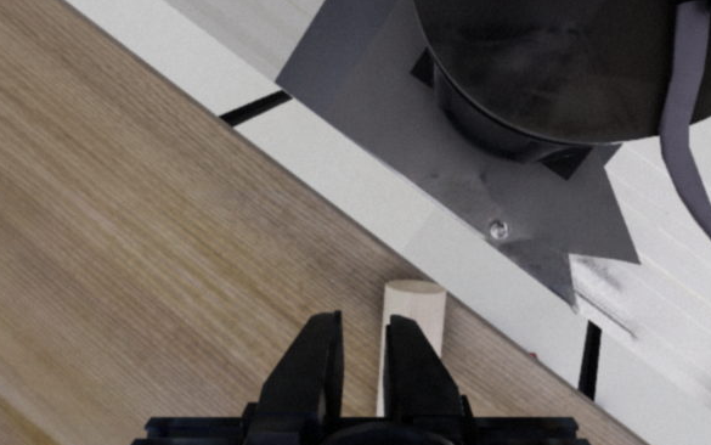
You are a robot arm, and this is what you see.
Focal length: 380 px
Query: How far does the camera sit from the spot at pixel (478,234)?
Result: I'd say 0.175 metres.
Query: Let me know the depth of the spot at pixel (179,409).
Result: Around 0.227 metres.
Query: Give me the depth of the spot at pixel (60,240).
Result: I'd say 0.238 metres.
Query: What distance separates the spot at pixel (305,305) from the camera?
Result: It's about 0.207 metres away.
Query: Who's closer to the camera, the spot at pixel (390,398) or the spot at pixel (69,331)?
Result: That would be the spot at pixel (390,398).
